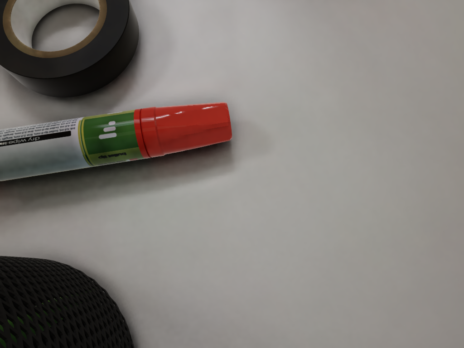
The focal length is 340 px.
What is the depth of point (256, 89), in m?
0.15
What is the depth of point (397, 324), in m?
0.13
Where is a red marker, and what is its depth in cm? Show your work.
Location: (55, 142)
Opposite edges: (68, 119), (75, 169)
Apparent span = sqrt((75 - 68)**2 + (169 - 119)**2) = 50 px
Physical span ~ 1.9 cm
Distance = focal length * physical span / apparent span = 340 * 1.9 / 50 = 12.9 cm
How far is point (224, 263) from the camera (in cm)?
13.1
